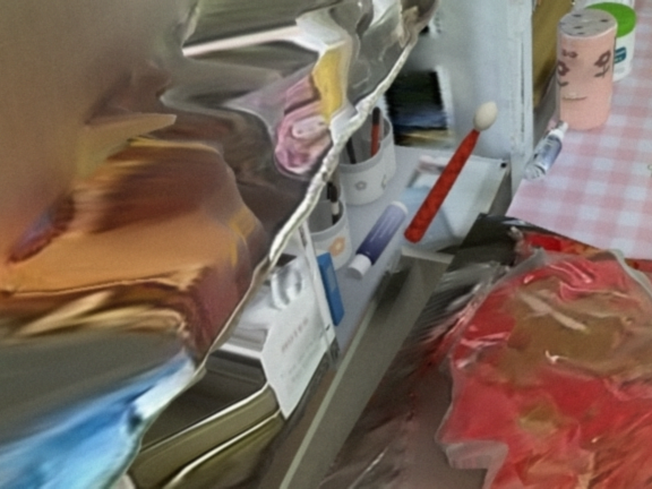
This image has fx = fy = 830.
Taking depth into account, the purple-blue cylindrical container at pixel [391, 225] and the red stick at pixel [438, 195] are 3.2 in apart.
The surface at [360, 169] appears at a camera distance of 44.6 in.
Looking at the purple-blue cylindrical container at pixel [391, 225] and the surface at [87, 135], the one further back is the purple-blue cylindrical container at pixel [391, 225].
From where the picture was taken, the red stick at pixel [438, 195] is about 42.1 in away.
